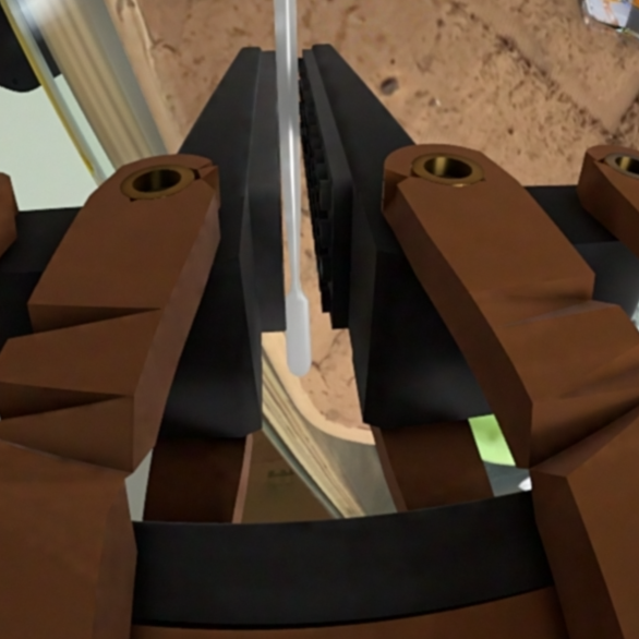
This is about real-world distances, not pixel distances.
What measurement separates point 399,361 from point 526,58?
0.16 metres

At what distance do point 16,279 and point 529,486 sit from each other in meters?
0.41

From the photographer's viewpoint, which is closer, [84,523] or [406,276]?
[84,523]

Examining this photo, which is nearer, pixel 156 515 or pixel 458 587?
pixel 458 587

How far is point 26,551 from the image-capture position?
0.02 m

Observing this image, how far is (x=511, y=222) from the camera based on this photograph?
0.03 m

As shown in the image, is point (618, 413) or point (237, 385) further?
point (237, 385)

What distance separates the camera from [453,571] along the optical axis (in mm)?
20

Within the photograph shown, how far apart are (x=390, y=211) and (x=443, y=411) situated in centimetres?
2.3

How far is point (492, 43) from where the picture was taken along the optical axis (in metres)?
0.15

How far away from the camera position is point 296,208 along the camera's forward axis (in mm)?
116

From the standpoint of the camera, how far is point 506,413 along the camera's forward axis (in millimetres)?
24

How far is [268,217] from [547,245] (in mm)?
29

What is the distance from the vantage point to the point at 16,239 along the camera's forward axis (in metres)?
0.04

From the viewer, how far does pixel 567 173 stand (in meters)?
0.19

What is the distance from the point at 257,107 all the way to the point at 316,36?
10.8 cm

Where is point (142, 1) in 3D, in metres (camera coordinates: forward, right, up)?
(0.140, -0.061, 0.105)

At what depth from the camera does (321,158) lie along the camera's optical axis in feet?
0.18

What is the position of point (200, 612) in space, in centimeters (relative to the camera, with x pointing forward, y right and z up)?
(1.9, -0.5, -1.3)

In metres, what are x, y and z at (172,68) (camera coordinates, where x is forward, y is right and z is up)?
(0.156, -0.052, 0.086)

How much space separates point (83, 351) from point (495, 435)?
27.6 cm
